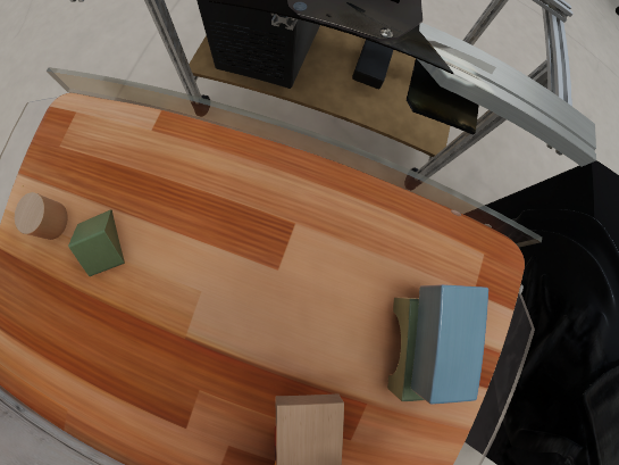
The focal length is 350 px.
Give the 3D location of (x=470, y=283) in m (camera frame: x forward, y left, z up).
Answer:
(0.223, -0.113, -0.033)

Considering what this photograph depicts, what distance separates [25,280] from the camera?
0.635 feet

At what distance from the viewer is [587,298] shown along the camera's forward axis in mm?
270

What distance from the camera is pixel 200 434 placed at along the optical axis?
190 mm

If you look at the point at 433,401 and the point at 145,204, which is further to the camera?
the point at 145,204

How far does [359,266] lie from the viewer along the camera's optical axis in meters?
0.217

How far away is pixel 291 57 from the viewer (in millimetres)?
530

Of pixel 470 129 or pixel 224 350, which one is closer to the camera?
pixel 224 350

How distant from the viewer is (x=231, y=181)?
8.60 inches

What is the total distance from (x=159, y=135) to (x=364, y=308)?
0.180 meters

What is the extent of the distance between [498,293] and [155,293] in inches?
9.30

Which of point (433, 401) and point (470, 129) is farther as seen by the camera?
point (470, 129)

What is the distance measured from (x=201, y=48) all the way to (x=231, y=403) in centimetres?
68.3

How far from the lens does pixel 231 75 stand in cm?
62.8

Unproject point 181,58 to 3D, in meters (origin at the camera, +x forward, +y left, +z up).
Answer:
(0.549, 0.224, 0.322)

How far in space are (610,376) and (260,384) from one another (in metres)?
0.331

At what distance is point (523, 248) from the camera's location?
1.309 feet
